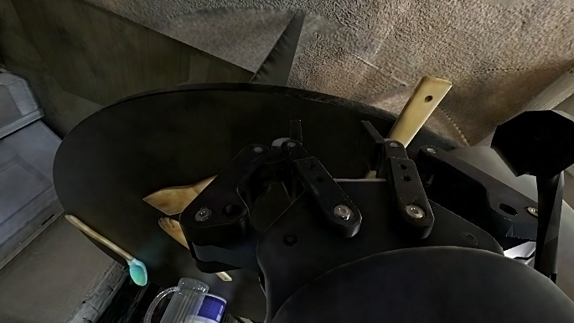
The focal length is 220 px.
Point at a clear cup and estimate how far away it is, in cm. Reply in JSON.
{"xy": [186, 309], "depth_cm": 61.1}
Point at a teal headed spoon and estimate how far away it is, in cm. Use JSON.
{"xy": [140, 272], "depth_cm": 65.4}
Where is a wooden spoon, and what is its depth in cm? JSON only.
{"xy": [418, 112], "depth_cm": 20.8}
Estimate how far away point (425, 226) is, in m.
0.07
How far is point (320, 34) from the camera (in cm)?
87.5
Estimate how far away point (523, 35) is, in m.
0.78
